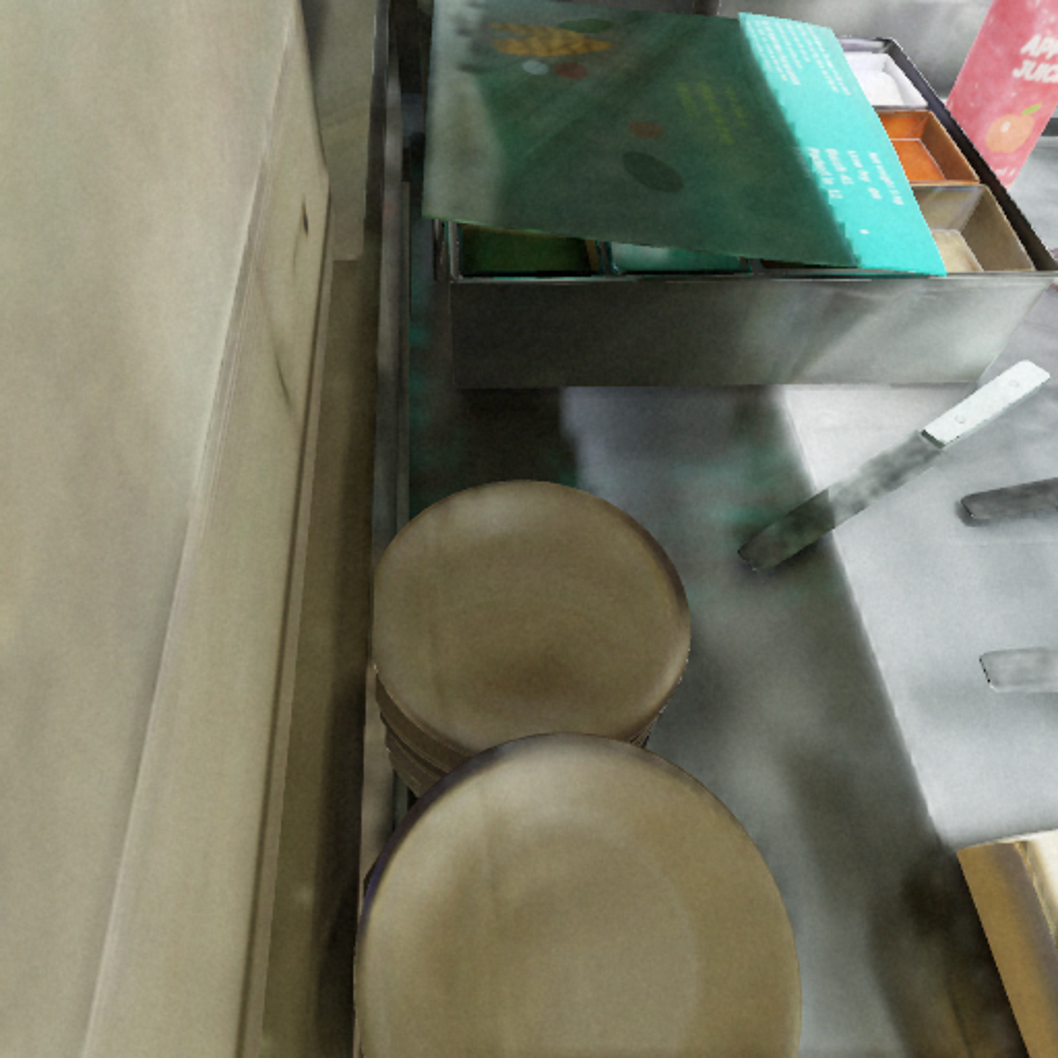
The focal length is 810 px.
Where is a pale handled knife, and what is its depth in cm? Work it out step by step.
Location: (970, 414)
Opposite edges: (884, 450), (905, 483)
Size in pixels = √((905 − 884)² + (483 − 450)²) = 39 px
Physical size ≈ 2.8 cm
Distance from the camera = focal length × physical size / size in pixels = 810 × 2.8 / 39 = 58.2 cm
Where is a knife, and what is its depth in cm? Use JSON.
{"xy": [982, 509], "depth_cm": 53.3}
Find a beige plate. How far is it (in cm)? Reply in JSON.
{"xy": [544, 569], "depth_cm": 37.4}
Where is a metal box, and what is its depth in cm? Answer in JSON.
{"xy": [734, 329], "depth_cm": 55.0}
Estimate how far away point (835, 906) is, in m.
0.395
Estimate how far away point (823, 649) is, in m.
0.478
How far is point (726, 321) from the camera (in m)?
0.543
